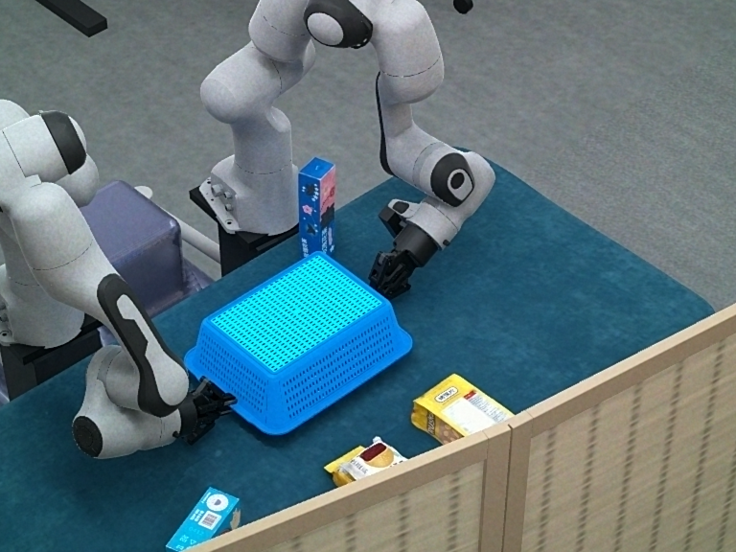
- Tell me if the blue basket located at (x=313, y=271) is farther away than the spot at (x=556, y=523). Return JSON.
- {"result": true}
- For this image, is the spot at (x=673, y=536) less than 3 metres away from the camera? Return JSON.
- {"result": true}
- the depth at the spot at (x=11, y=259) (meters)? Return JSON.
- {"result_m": 3.34}
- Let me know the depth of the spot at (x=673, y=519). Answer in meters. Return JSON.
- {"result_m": 2.42}
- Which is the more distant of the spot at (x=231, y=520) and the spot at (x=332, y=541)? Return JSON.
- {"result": "spot at (x=231, y=520)"}
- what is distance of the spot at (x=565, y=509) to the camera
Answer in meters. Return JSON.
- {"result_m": 2.25}
